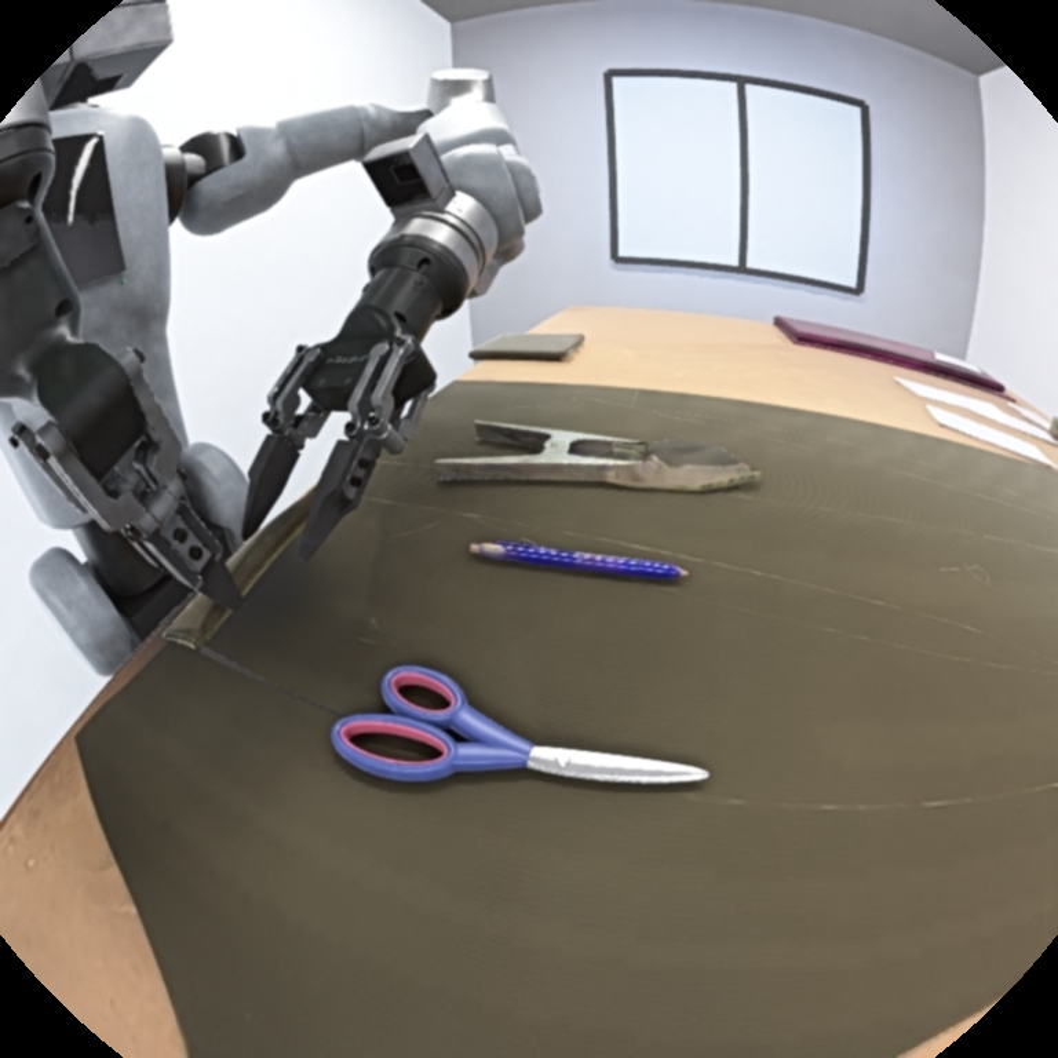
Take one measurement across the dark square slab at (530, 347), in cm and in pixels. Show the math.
True size ≈ 19.6 cm
Edges: (476, 347), (578, 347)
Size in the image = 578 − 476 = 102 px
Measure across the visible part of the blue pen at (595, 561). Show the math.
True size ≈ 15.3 cm
Edges: (471, 545), (687, 574)
Size in the image = √((687 − 471)² + (574 − 545)²) = 218 px
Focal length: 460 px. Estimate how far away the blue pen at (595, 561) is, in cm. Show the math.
Depth = focal length × true size / size in the image = 460 × 15.3 / 218 = 32.3 cm
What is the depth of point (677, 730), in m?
0.207
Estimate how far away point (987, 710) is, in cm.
17.0
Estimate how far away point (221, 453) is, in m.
0.431
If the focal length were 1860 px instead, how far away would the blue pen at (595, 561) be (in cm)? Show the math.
Depth = focal length × true size / size in the image = 1860 × 15.3 / 218 = 130.5 cm
